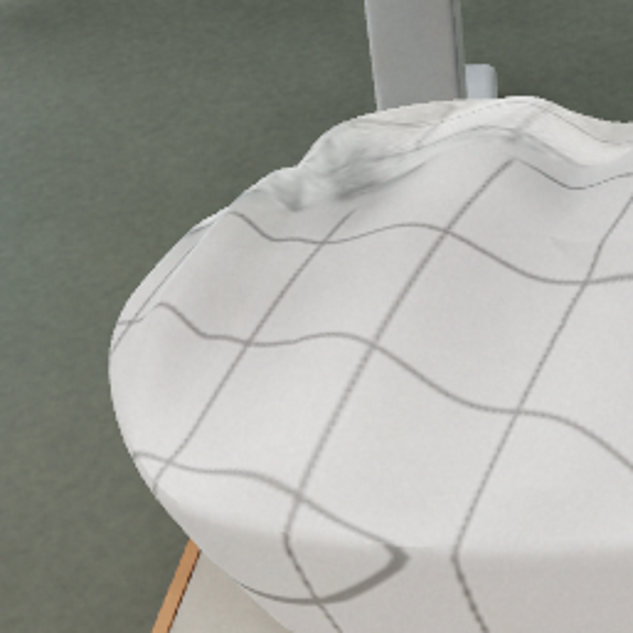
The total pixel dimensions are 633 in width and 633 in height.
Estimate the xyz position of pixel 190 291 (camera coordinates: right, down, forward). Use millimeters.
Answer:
(-38, -7, 555)

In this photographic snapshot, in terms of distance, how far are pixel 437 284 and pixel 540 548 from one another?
8.4 cm

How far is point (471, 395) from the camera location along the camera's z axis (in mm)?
507

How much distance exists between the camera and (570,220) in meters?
0.54

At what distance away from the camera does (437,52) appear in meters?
1.06

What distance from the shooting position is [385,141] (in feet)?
2.02

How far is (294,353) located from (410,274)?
0.04 meters

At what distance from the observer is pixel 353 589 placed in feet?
1.68

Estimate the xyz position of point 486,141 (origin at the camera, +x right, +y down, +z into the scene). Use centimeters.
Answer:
(5.3, -5.4, 57.1)

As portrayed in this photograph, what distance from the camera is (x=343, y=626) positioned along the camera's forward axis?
0.54 metres

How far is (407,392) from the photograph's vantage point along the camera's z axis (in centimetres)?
50.7

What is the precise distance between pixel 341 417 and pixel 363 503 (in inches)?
0.96

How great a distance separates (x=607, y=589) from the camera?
1.623ft

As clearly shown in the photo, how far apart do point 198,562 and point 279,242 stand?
4.50 inches

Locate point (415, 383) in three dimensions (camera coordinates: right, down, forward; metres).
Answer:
(0.027, 0.018, 0.509)

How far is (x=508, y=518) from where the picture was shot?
48.3 cm

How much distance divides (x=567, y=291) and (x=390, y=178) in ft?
0.30
